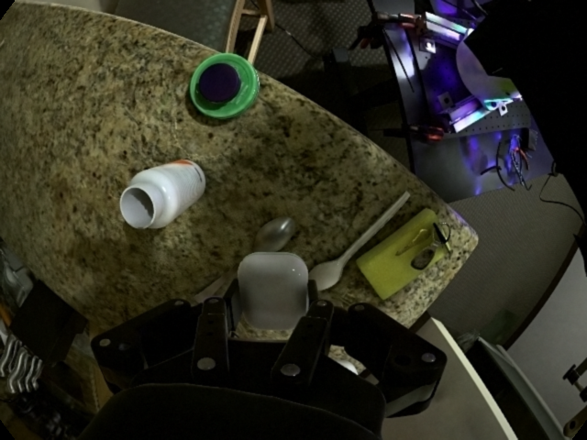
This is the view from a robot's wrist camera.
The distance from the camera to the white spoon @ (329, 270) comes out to 28 cm.
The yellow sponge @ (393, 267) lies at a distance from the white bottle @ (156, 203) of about 26 cm.
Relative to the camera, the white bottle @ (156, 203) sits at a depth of 16 cm.
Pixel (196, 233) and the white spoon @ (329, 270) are 16 cm apart.
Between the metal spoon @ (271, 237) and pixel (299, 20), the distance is 124 cm.
